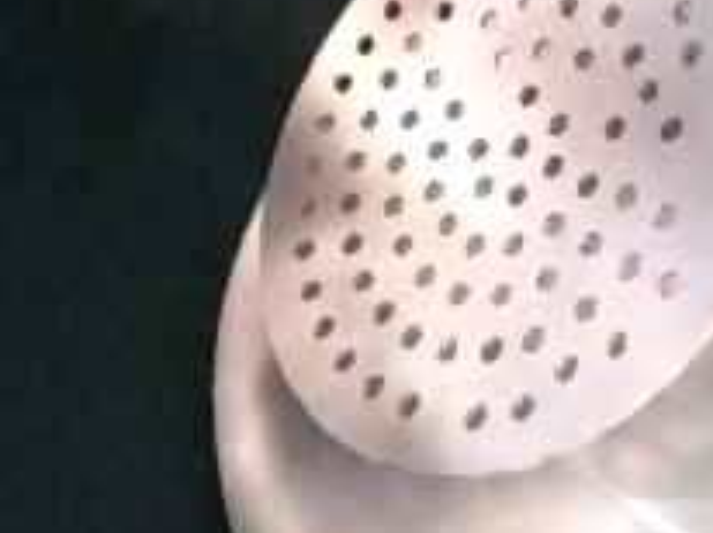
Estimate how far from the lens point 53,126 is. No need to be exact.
Roughly 6 inches.
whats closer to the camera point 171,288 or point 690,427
Point 690,427.
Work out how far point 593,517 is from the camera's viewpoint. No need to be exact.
Roughly 4 inches.
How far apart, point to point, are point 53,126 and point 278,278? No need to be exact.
Roughly 3 inches.
